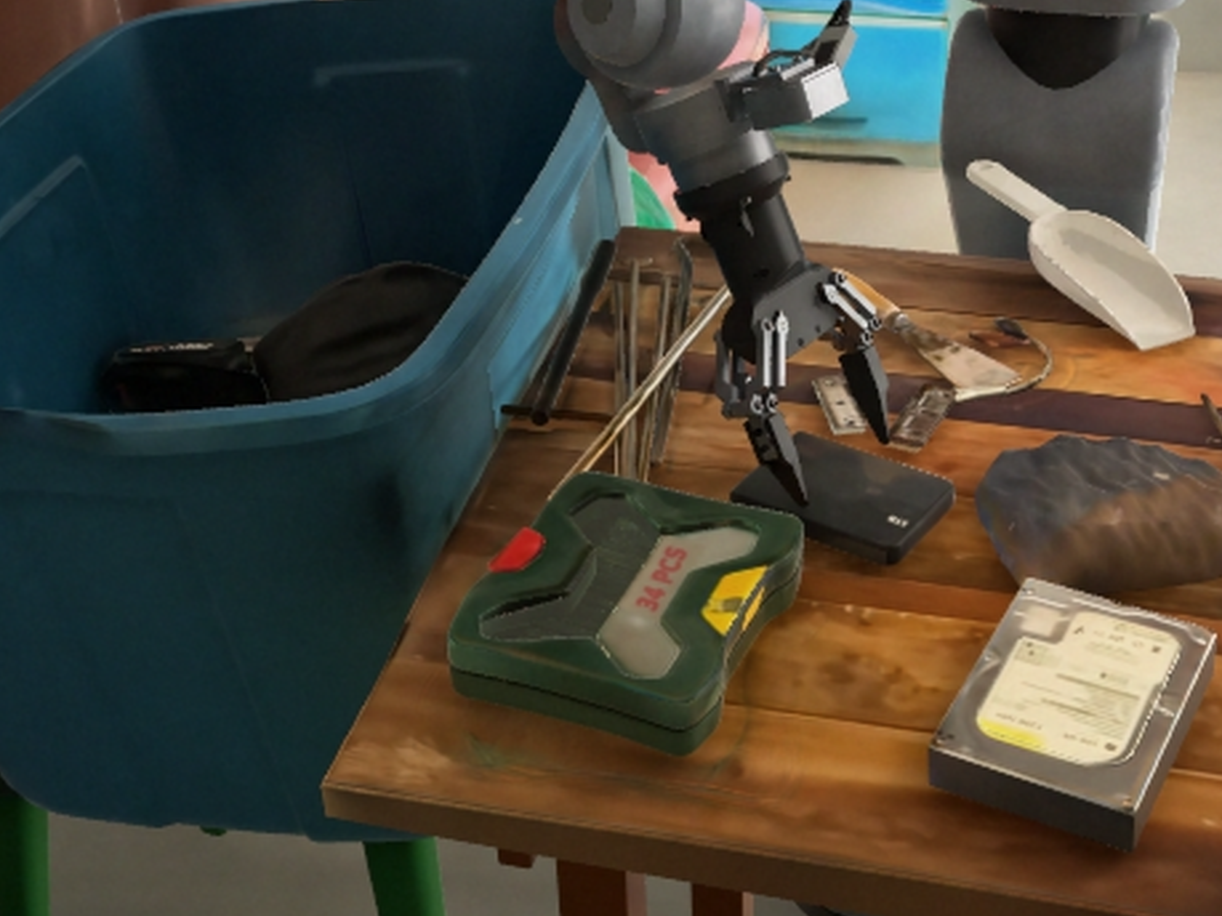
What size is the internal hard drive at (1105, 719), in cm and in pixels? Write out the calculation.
True size ≈ 10.9 cm
Opposite edges: (971, 673), (1181, 745)
Apparent size = √((1181 - 971)² + (745 - 673)²) = 222 px
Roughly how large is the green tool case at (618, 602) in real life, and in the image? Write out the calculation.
True size ≈ 15.0 cm
Opposite edges: (490, 566), (753, 641)
Apparent size = √((753 - 490)² + (641 - 566)²) = 273 px
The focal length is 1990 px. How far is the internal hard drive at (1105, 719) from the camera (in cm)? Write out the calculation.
Depth = focal length · true size / apparent size = 1990 · 10.9 / 222 = 97.7 cm
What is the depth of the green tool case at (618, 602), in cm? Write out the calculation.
Depth = focal length · true size / apparent size = 1990 · 15.0 / 273 = 109.3 cm
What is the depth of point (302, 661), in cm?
126.0
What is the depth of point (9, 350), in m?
1.540
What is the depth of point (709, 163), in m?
1.117
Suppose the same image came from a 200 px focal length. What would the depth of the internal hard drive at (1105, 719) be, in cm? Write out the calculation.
Depth = focal length · true size / apparent size = 200 · 10.9 / 222 = 9.8 cm
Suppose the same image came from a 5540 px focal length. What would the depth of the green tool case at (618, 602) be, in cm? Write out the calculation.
Depth = focal length · true size / apparent size = 5540 · 15.0 / 273 = 304.4 cm
